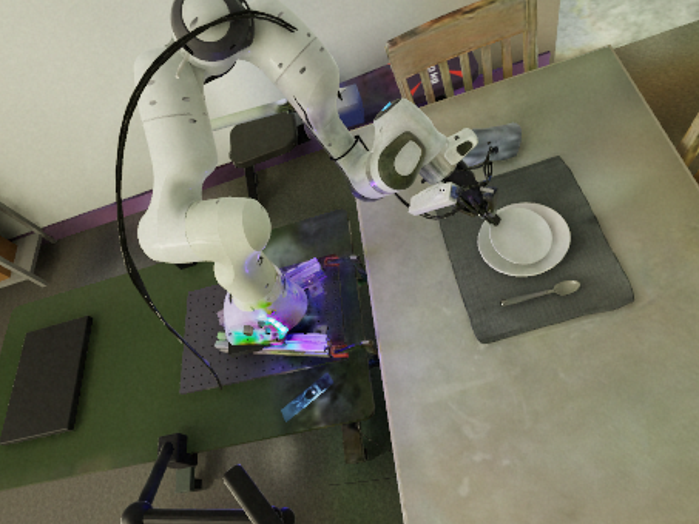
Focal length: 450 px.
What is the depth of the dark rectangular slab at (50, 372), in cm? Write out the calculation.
Actual size ≈ 35.3 cm
Edge pixels: (35, 439), (63, 322)
Size in the image = sqrt((63 - 35)^2 + (439 - 322)^2) = 120 px
Depth = focal length * actual size / size in the image = 450 * 35.3 / 120 = 132.4 cm
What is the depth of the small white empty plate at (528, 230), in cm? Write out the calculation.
Actual size ≈ 14.1 cm
Edge pixels: (489, 235), (552, 235)
Size in the image = 552 - 489 = 63 px
Depth = focal length * actual size / size in the image = 450 * 14.1 / 63 = 100.7 cm
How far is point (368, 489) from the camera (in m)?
1.653
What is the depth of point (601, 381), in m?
0.879
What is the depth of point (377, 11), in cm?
189.5
